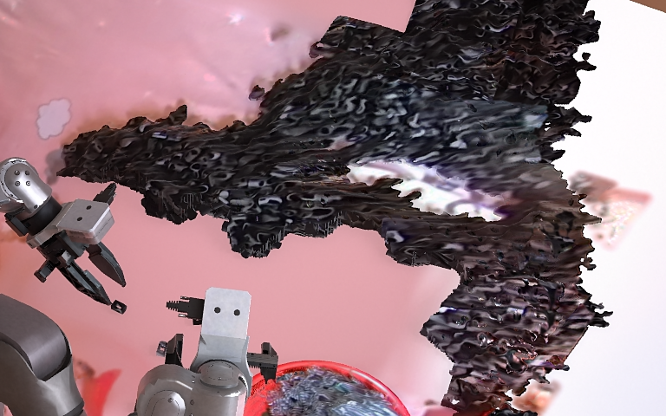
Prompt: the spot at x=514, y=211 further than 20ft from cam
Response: no

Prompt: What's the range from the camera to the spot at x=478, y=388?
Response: about 7.9ft

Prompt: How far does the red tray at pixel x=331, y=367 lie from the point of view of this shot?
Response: about 7.9ft

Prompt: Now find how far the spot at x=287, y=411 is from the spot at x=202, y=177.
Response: about 1.1ft

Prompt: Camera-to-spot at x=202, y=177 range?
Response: about 8.4ft

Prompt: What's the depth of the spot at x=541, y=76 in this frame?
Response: about 8.9ft

